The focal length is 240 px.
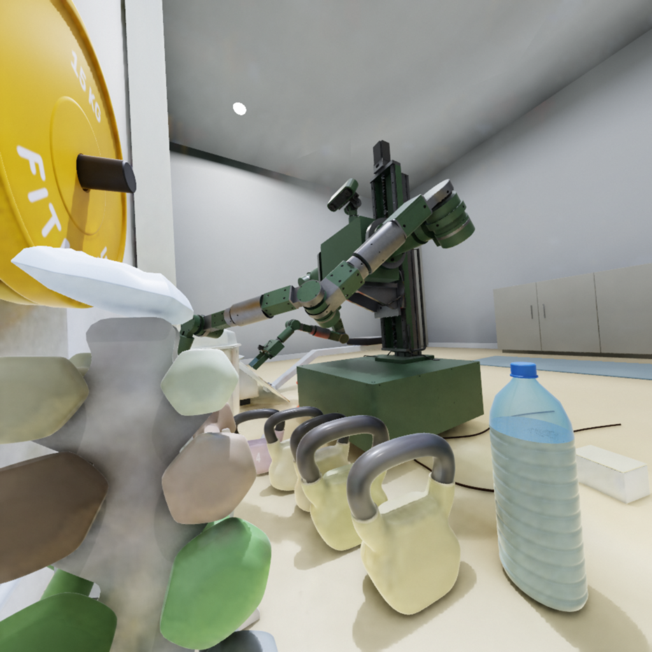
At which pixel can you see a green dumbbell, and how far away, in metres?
[235,554], 0.194 metres

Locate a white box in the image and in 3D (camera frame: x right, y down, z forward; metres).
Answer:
[590,460], at (0.583, 0.295, 0.522)

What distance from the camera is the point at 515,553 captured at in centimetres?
33.3

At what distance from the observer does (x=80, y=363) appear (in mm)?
246

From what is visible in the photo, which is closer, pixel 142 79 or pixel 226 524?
pixel 226 524

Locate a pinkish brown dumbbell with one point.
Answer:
(191, 481)

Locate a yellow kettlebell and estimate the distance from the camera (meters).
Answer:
[405, 530], 0.330 meters

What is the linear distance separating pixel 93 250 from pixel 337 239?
0.68 m

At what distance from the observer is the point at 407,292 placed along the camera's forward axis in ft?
3.13

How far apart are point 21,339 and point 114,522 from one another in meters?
0.40

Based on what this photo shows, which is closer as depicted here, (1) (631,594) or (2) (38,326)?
(1) (631,594)

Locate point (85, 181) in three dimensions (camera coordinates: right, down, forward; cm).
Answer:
(-38.2, -22.9, 37.6)

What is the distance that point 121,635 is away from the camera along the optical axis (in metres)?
0.19

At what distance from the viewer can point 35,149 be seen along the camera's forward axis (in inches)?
10.88

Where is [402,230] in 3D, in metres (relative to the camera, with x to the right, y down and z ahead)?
(0.174, -0.218, 0.543)

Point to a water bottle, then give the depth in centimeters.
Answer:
[545,482], 30.9 centimeters

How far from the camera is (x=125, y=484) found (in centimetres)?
19.3

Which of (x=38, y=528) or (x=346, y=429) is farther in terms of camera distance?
(x=346, y=429)

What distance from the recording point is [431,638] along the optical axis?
290 millimetres

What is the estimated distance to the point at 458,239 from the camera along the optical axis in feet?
1.93

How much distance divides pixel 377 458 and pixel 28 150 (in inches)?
22.12

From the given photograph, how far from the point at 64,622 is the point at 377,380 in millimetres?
588
